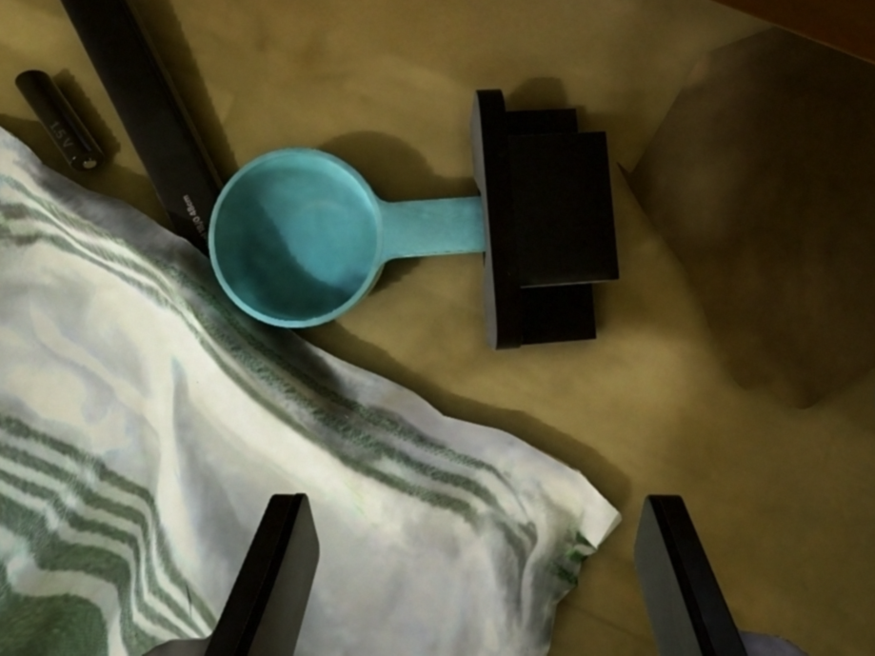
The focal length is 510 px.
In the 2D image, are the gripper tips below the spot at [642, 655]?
Nope

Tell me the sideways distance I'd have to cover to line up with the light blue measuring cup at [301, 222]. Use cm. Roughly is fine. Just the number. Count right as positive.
-8

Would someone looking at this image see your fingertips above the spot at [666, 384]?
Nope

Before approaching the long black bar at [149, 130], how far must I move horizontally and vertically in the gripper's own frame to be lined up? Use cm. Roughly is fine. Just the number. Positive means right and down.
(-14, -5)

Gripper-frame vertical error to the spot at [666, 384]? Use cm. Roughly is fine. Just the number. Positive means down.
5

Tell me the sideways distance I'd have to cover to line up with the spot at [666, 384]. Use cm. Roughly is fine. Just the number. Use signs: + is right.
8

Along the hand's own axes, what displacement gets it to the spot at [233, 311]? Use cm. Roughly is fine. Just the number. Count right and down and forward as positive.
(-10, 1, 10)

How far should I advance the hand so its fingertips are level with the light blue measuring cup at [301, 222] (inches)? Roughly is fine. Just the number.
5

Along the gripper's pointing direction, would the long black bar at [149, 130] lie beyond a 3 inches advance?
Yep

